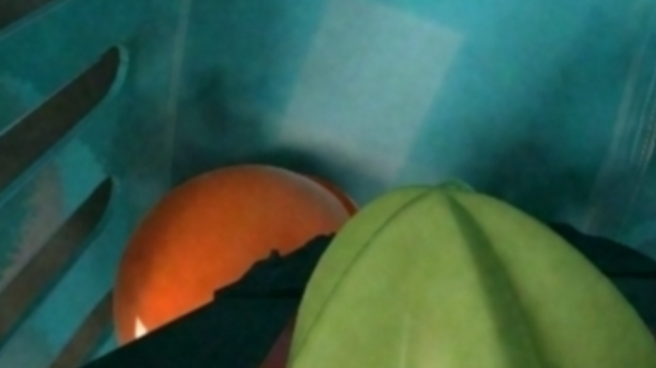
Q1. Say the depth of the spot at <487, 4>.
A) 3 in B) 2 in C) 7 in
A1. C) 7 in

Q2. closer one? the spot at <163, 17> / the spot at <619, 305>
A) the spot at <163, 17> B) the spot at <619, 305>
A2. B) the spot at <619, 305>

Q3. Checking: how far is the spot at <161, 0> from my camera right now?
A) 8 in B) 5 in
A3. A) 8 in

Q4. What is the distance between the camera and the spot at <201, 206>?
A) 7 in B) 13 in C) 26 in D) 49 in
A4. A) 7 in

